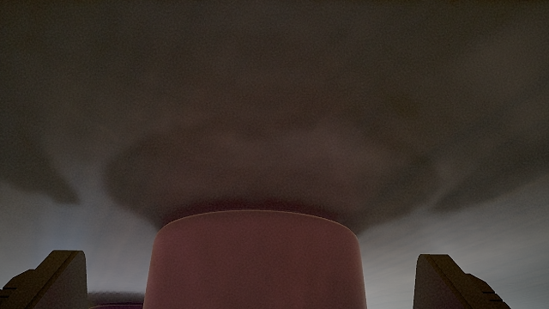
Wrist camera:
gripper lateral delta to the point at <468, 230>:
right 6.1 cm
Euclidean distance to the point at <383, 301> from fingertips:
14.4 cm
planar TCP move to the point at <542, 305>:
right 14.5 cm and down 6.8 cm
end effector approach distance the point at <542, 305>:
11.5 cm
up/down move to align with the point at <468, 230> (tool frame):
up 1.0 cm
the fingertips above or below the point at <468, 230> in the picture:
below
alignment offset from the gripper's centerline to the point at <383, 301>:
right 6.4 cm and down 6.4 cm
